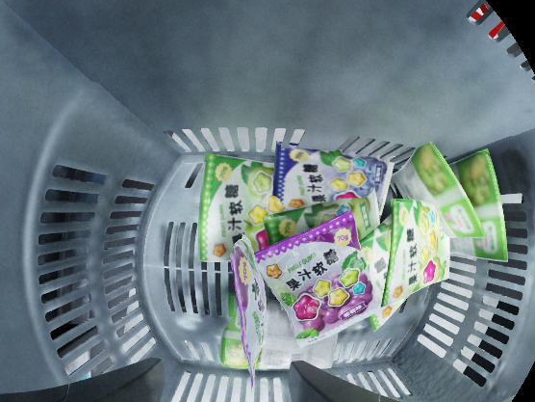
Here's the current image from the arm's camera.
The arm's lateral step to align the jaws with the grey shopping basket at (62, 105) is 97 mm left.
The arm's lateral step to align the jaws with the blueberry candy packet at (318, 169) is 83 mm right.
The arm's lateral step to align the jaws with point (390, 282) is 171 mm right.
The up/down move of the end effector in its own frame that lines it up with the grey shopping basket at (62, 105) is 119 mm up.
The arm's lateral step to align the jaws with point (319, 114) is 60 mm right.
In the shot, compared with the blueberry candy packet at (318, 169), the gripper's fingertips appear lower.
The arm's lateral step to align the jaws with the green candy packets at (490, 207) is 249 mm right.
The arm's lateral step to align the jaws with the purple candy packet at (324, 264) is 85 mm right.
